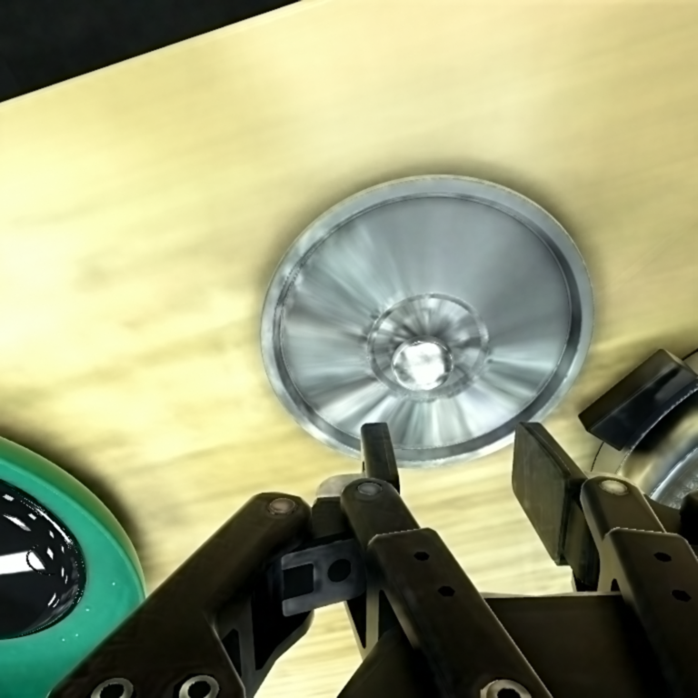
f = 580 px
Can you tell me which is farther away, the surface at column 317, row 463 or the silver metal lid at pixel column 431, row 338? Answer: the surface at column 317, row 463
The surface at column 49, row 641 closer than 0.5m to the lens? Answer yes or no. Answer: yes
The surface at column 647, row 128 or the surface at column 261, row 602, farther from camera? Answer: the surface at column 647, row 128
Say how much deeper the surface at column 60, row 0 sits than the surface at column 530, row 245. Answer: 0.596m
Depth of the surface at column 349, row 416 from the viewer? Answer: 0.228m
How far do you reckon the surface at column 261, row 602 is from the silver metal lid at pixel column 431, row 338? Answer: 0.110m
